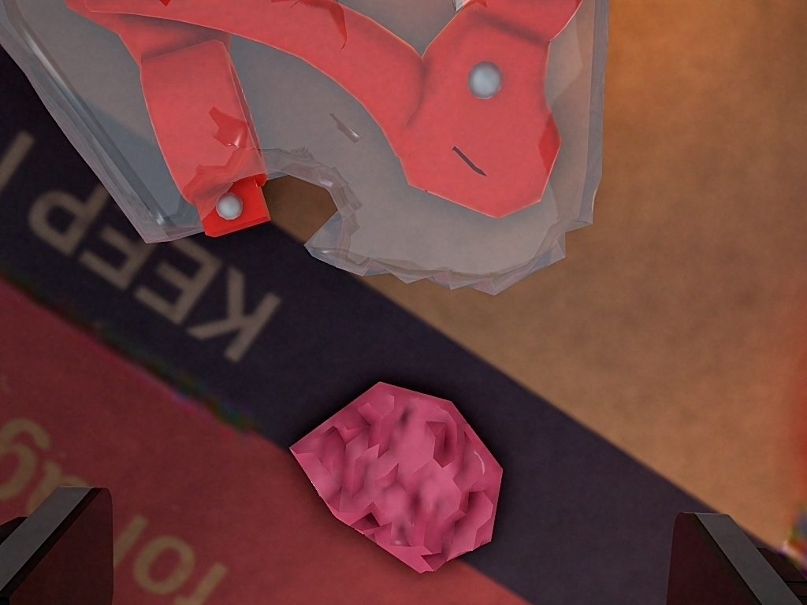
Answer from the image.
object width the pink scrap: 4.4 centimeters
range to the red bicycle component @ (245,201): 22.6 centimeters
